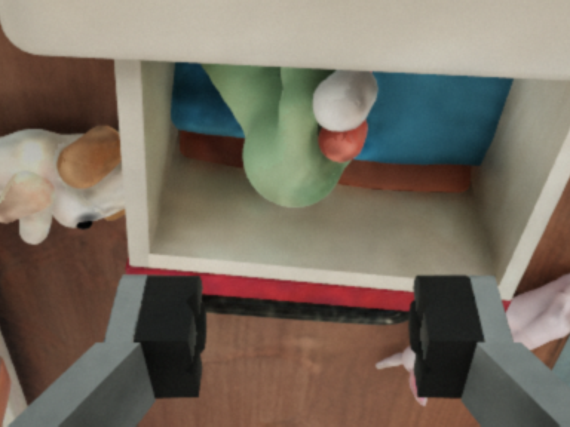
What depth would a depth sensor at the camera report for the spot at (367,147) (centimetres)? Reply in plain English. -> The camera depth at the spot at (367,147) is 21.7 centimeters.
Need the farther of the spot at (226,175) and the spot at (137,129) from the camera. Reply in plain English. -> Between the spot at (137,129) and the spot at (226,175), the one that lies farther from the camera is the spot at (226,175).
I'd like to know the distance between the spot at (306,399) and the spot at (496,0). (Unit: centimetres) Reply in plain English. -> Measured point to point, the spot at (306,399) and the spot at (496,0) are 30.2 centimeters apart.
distance from camera to the spot at (327,25) (centimetres)? Reply in plain English. -> The z-distance from the camera to the spot at (327,25) is 12.9 centimeters.
Please tell me the depth of the spot at (558,71) as seen from the camera. (Unit: centimetres) Reply in plain English. -> The camera sees the spot at (558,71) at a depth of 13.4 centimeters.
